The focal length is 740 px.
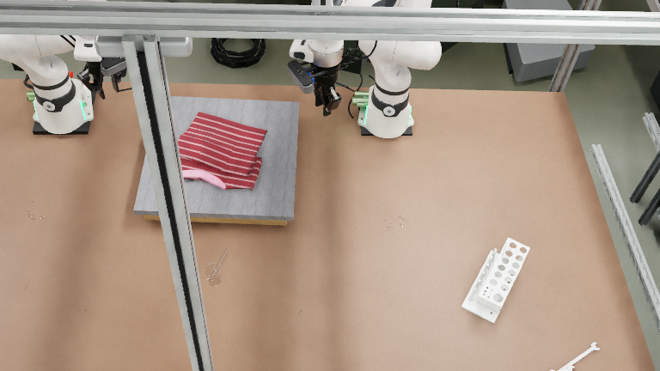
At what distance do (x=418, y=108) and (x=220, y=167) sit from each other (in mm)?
738

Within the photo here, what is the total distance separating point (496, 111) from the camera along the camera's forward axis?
254.2cm

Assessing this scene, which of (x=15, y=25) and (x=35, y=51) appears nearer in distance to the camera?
(x=15, y=25)

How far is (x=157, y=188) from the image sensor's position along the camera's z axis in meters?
1.099

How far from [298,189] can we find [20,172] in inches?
33.66

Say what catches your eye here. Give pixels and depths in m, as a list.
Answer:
- white test tube rack [481, 303]: 2.052 m
- board [281, 144]: 2.296 m

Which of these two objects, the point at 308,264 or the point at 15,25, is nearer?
the point at 15,25

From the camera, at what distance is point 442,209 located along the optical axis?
7.440 ft

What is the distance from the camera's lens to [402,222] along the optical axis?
87.69 inches

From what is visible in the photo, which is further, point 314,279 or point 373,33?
point 314,279

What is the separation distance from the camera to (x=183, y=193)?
114.0cm

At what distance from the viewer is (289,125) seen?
7.700 feet

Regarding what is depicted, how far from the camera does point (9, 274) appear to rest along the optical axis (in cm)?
204.4

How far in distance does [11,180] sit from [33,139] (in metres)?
0.171

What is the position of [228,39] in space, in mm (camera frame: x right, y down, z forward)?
(-519, -742, 3765)

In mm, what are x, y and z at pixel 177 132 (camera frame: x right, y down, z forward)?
(-475, -165, 2303)

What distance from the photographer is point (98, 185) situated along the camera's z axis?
2250 millimetres

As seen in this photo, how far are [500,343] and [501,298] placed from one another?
0.125 m
